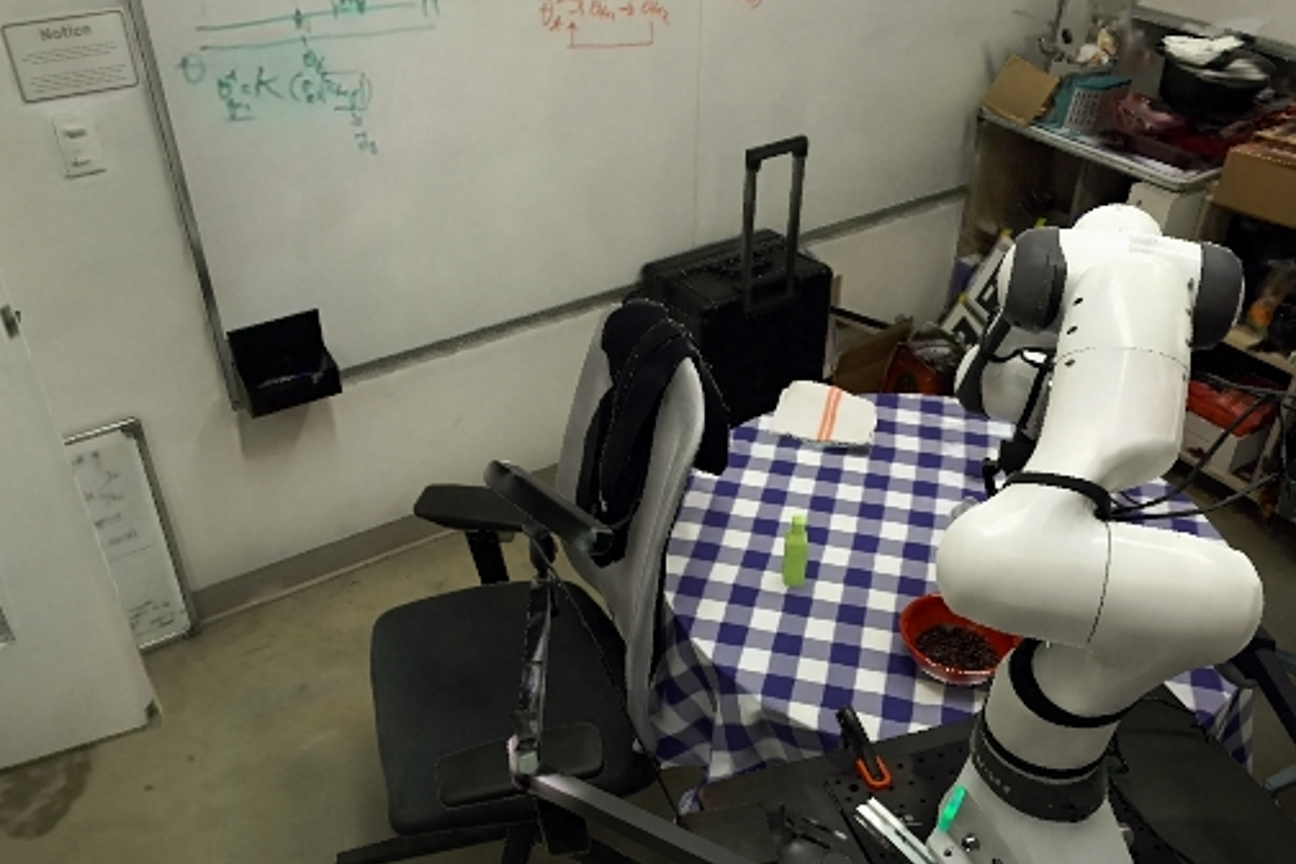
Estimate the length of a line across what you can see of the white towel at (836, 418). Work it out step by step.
Real span ≈ 18.2 cm
Opposite edges: (776, 405), (873, 427)
Span in the image = √((873 - 776)² + (427 - 405)²) = 99 px
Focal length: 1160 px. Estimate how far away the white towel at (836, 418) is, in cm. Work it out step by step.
Depth = focal length · real span / span in the image = 1160 · 18.2 / 99 = 213.3 cm
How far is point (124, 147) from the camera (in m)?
2.18
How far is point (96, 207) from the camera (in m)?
2.21
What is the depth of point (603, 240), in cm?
283.7
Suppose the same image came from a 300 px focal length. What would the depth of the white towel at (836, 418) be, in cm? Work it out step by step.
Depth = focal length · real span / span in the image = 300 · 18.2 / 99 = 55.2 cm
